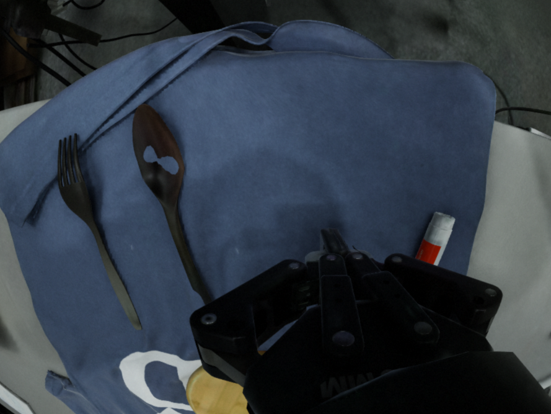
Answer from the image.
Question: the spot at (413, 318) further from lens than the red marker near (430, 253)
Yes or no?
Answer: no

Question: In this picture, how far from the camera is the spot at (412, 119)?
Answer: roughly 6.4 in

Question: What's the depth to the spot at (181, 177)?
Answer: roughly 6.8 in

Question: Is the black plastic fork near (74, 201) nearer the camera than the spot at (427, 298), or is it the reverse?
Answer: the spot at (427, 298)

Question: camera to the dark plastic spoon near (145, 124) distance pls
Answer: roughly 6.3 in

Question: How far away does the spot at (477, 91) sit from the point where this was shot?
Answer: roughly 5.9 in

